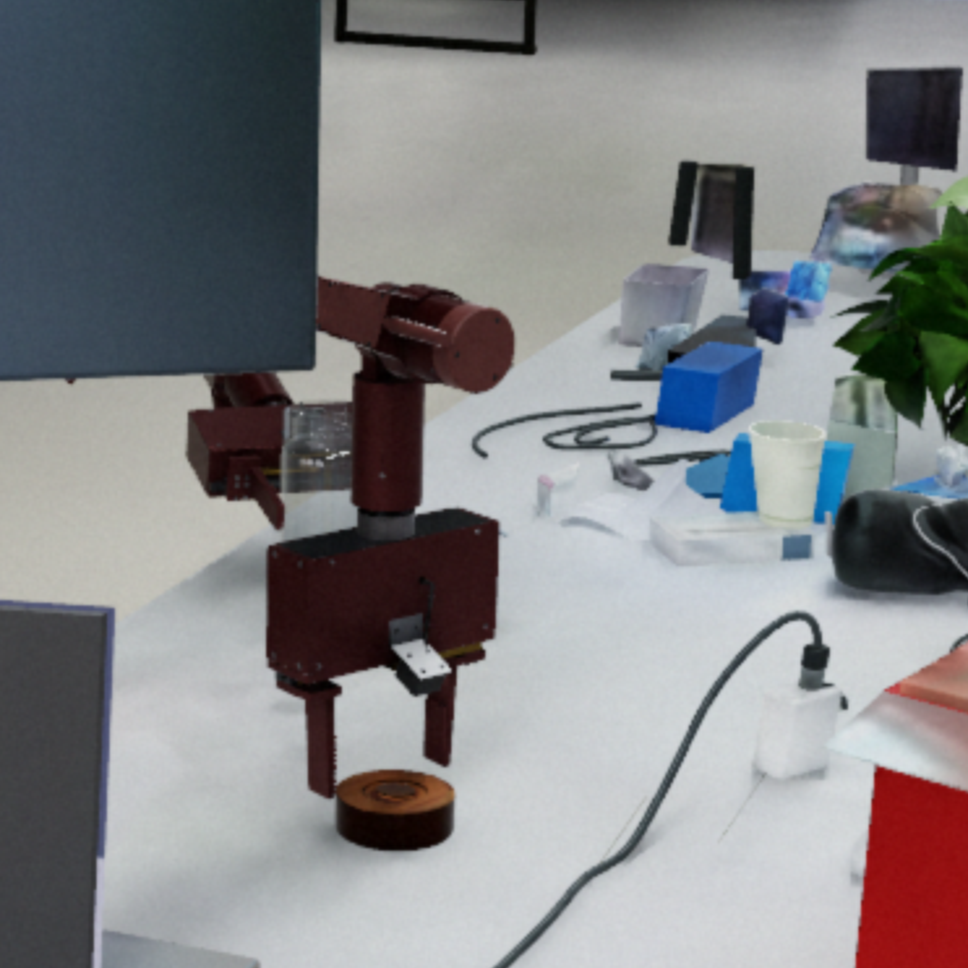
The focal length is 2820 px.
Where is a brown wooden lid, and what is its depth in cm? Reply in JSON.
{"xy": [361, 804], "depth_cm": 185.3}
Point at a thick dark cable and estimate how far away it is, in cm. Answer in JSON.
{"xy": [536, 935], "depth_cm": 171.7}
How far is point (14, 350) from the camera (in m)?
1.30
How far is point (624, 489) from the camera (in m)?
2.70
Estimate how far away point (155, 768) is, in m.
1.98
